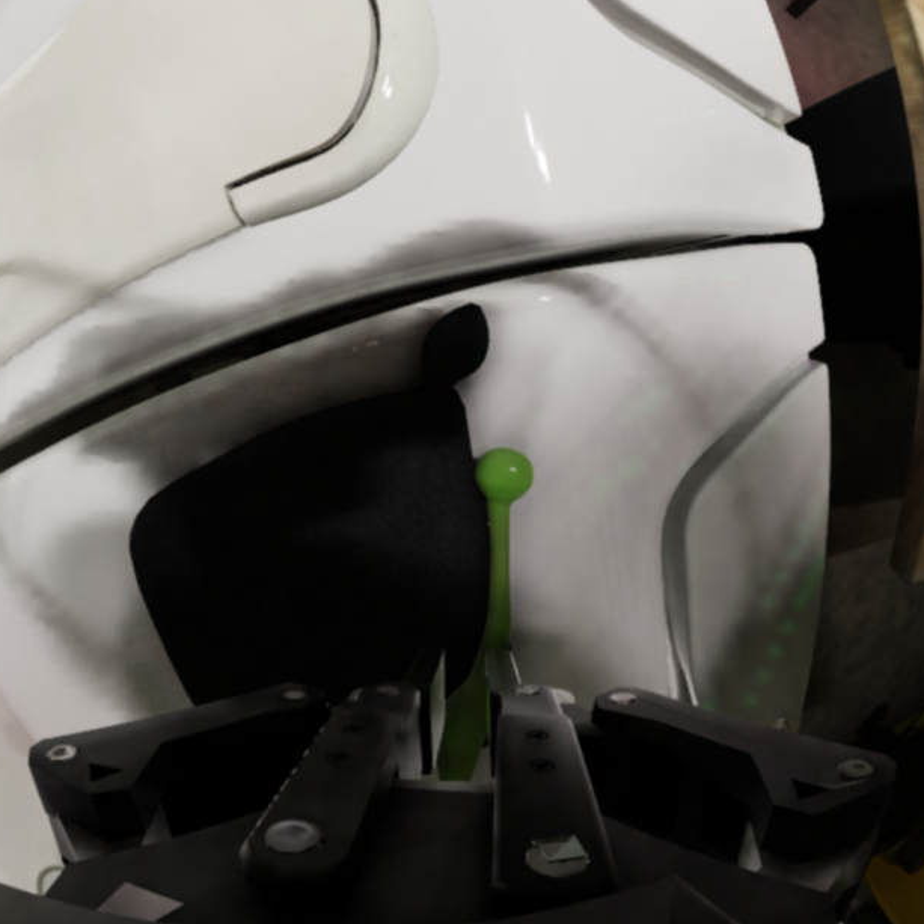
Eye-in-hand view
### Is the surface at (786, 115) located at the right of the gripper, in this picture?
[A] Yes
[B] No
[A]

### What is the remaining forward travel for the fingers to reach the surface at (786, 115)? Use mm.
24mm.

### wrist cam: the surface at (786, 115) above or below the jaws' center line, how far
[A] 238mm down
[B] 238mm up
[B]

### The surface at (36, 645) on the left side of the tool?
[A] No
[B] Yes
[B]

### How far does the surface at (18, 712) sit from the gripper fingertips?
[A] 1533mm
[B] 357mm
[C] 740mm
[B]

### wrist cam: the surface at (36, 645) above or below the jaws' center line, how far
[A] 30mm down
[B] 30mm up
[A]

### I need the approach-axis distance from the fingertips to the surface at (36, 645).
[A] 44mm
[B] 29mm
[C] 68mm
[C]

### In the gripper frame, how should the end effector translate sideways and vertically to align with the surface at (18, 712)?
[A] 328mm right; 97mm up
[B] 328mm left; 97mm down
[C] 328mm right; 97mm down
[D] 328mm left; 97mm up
[B]

